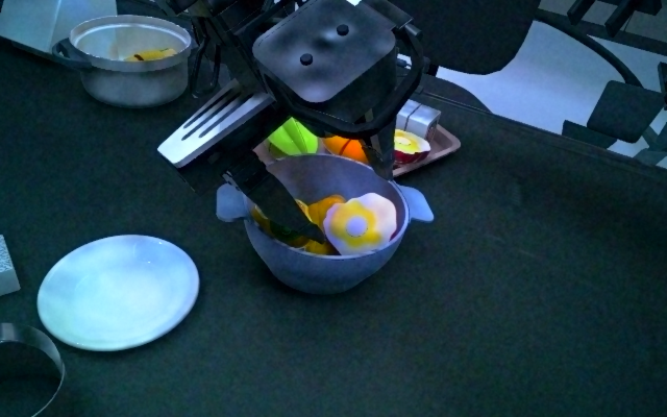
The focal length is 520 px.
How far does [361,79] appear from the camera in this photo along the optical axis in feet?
0.675

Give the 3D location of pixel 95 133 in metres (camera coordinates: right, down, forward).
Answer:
(-0.226, -0.071, 0.497)

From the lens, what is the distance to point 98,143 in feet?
1.596

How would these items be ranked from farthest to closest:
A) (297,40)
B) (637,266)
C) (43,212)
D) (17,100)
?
(17,100)
(637,266)
(43,212)
(297,40)

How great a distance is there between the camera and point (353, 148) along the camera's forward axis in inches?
18.85

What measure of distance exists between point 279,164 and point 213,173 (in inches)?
5.00

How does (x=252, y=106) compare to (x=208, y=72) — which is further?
(x=208, y=72)

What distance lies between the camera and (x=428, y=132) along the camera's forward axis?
0.534 metres

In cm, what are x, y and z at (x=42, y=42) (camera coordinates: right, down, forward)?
(-31.0, -17.7, 55.7)

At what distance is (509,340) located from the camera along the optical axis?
373 mm

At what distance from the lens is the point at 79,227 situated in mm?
400

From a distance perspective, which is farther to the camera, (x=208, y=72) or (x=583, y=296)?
(x=208, y=72)

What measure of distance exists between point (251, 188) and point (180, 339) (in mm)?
115

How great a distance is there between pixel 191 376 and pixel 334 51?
0.703 feet

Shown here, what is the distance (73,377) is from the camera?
1.005 ft

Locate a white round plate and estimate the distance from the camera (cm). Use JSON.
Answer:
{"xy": [143, 299], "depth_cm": 35.3}

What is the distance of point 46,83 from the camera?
0.555 meters

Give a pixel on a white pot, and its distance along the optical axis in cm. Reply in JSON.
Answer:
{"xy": [102, 50], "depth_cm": 57.8}

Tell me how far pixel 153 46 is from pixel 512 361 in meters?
0.498
